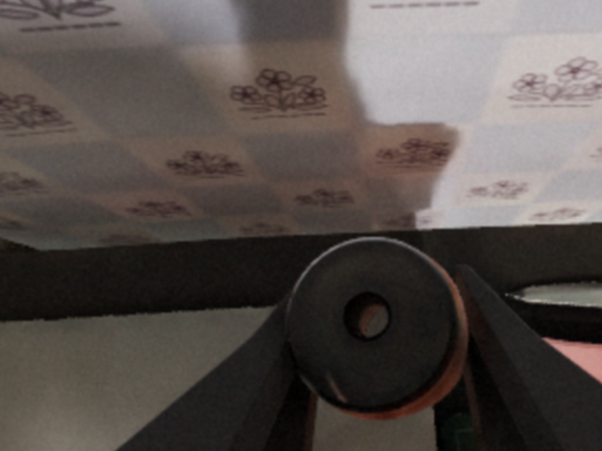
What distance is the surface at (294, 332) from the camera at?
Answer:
8.0 centimetres
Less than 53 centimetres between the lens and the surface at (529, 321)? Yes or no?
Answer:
Yes
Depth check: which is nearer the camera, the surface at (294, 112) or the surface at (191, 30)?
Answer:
The surface at (191, 30)
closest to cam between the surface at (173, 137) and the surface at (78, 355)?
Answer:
The surface at (173, 137)
